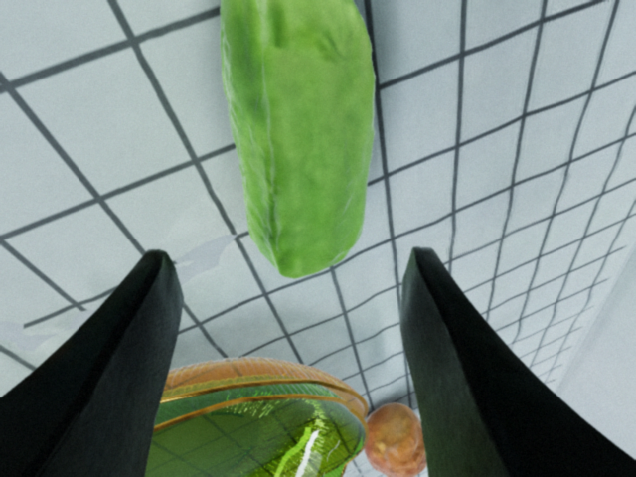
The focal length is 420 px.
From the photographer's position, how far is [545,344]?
467mm

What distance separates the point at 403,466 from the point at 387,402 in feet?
0.19

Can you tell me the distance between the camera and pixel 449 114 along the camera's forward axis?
19.7 centimetres

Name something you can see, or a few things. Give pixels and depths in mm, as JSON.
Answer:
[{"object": "green vegetable", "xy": [285, 96], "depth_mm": 117}]

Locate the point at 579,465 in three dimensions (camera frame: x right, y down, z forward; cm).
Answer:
(3.8, 3.3, 6.1)

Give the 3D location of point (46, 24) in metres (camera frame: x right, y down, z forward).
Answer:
(-0.078, -0.061, 0.121)

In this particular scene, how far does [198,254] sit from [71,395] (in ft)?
0.42

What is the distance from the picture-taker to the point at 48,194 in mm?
154

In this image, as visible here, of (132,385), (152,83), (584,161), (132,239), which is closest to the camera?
(132,385)

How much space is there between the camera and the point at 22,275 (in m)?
0.17

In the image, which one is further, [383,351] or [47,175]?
[383,351]

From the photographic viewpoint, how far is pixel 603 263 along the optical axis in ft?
1.24

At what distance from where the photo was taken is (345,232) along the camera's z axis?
0.529 ft

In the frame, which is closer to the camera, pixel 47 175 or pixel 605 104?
pixel 47 175

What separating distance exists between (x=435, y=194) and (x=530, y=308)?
22.0 cm

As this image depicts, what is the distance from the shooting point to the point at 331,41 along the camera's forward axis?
11.2 centimetres

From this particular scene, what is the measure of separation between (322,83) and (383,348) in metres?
0.25

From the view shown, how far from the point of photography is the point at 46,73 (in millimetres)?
129
